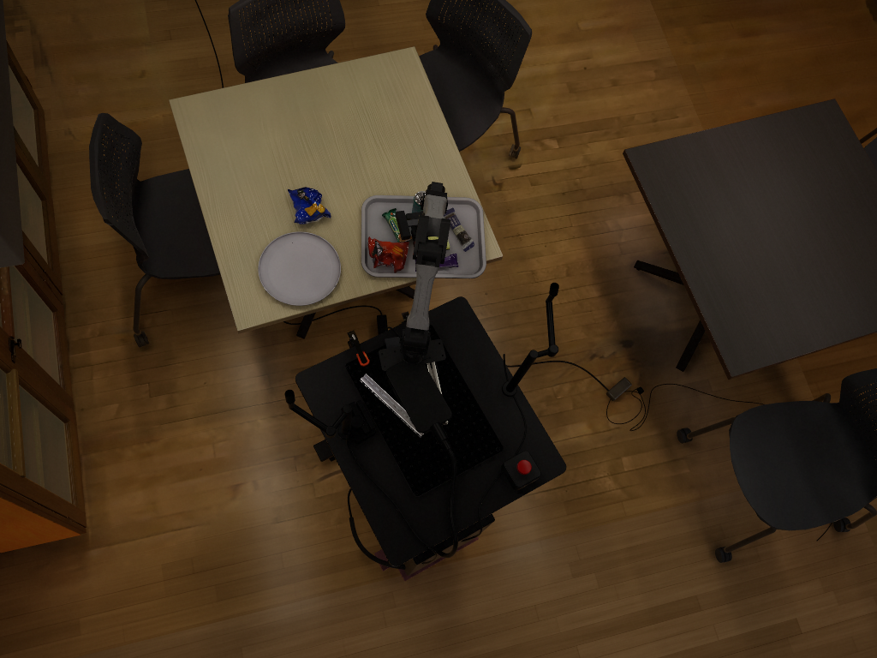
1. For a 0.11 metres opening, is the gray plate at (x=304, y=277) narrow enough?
no
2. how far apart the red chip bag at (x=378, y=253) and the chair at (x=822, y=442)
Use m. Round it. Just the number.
1.8
